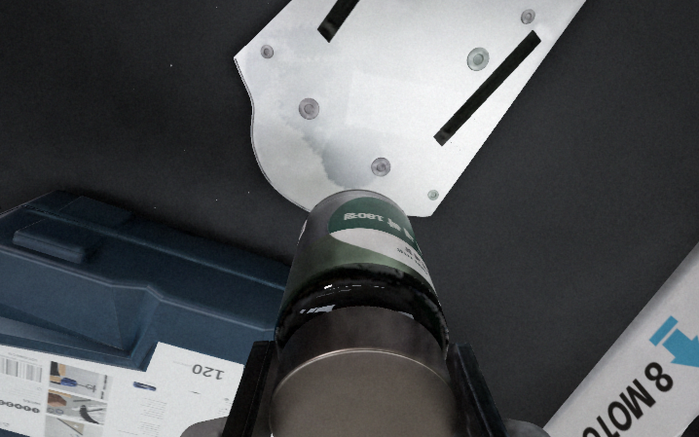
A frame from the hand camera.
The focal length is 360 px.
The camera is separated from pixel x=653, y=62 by 276 millimeters.
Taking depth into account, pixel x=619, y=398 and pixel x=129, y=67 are 547 millimeters apart.
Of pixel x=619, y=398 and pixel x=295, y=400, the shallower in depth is pixel x=295, y=400.
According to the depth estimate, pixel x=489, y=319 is 372 millimeters from the camera.
